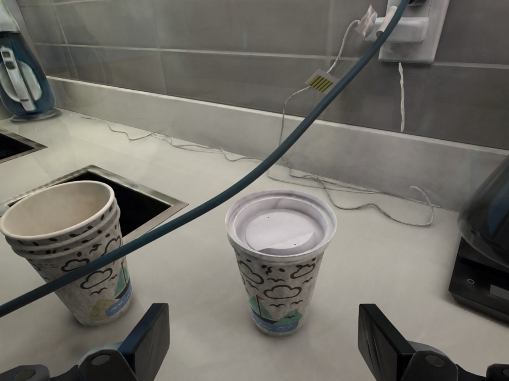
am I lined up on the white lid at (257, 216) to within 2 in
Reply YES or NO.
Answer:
YES.
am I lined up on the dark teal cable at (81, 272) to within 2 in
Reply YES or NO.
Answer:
NO.
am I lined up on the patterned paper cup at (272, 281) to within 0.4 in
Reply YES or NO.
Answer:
NO.
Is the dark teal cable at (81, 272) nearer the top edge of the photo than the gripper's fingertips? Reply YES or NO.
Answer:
YES.
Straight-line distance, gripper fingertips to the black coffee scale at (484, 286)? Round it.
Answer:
The fingertips are 11 in from the black coffee scale at (484, 286).
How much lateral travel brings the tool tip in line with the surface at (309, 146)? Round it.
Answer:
4 in right or so.
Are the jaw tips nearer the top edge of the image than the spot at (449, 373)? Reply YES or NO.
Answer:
YES.
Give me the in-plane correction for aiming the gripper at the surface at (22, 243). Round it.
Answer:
The move is 7 in left and 0 in up.
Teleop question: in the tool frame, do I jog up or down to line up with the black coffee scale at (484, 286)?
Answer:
For pointing at the black coffee scale at (484, 286), the required vertical shift in the gripper frame is down.
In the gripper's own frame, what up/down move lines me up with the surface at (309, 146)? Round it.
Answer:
The TCP, moving up or down in the gripper frame to center on the surface at (309, 146), needs to go 4 in up.
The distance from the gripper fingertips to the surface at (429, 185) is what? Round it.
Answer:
It's 16 in.
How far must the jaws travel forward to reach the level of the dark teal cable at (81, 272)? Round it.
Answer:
Approximately 3 in.
